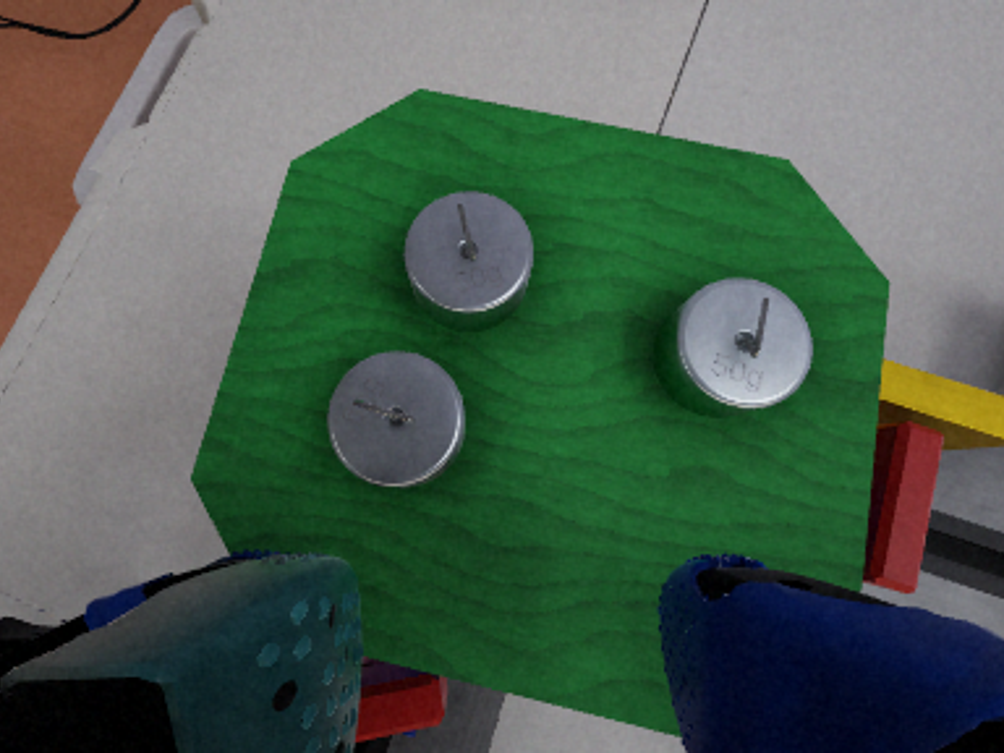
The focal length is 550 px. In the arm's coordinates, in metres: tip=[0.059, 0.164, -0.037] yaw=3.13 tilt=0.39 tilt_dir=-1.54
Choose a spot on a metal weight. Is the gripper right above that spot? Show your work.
Metal weight: pixel (699, 362)
Going straight down, the gripper lands at: (497, 564)
Error right in the picture ≈ 0.036 m
Error up in the picture ≈ 0.036 m
Picture right, in the arm's axes = (cos(yaw), sin(yaw)) = (cos(3.13), sin(3.13)) = (-1.000, 0.012)
Picture up, in the arm's axes = (-sin(yaw), cos(yaw)) = (-0.012, -1.000)
Move = error right * picture right + error up * picture up = 0.036 * (-1.000, 0.012) + 0.036 * (-0.012, -1.000) = (-0.036, -0.036) m
Goal = tip + move = (0.059, 0.164) + (-0.036, -0.036) = (0.023, 0.128) m
Distance to move = sqrt((-0.036)^2 + (-0.036)^2) = 0.051 m
Lined up (within 0.02 m)? 0.051 >= 0.02, so no
